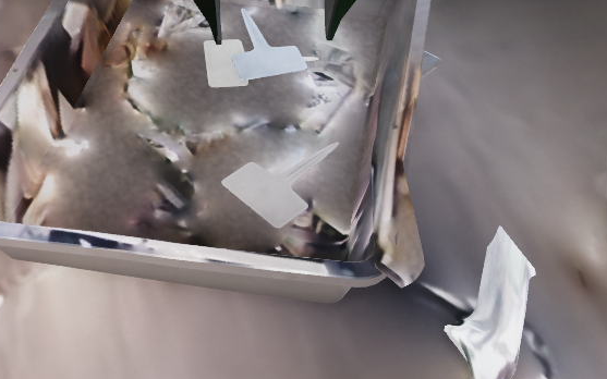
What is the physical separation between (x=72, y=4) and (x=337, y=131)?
239 millimetres

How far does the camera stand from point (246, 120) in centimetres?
63.1

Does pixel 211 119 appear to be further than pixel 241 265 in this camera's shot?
Yes

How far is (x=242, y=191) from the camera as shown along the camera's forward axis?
22.77 inches

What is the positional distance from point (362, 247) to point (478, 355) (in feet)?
0.340

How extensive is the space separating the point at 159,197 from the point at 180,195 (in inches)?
0.60

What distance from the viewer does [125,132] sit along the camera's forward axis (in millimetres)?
611

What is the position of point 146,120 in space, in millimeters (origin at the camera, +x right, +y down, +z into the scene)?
(-126, -56, 622)

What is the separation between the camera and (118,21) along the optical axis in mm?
699

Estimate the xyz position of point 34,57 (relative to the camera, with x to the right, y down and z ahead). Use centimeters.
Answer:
(-20.3, -10.0, 58.1)

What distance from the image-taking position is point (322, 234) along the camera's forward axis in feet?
1.825

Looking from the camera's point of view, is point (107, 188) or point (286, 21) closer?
point (107, 188)

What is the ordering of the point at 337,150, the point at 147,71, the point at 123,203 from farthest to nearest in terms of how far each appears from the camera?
the point at 147,71 > the point at 337,150 > the point at 123,203

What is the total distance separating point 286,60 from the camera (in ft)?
2.237

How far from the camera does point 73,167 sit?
0.582m

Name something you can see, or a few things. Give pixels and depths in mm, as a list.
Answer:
- crumpled white wrapper [493,358]: 508 mm
- tag [222,71]: 669 mm

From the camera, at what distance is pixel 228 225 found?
0.555 meters

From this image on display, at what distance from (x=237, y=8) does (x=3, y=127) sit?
0.896ft
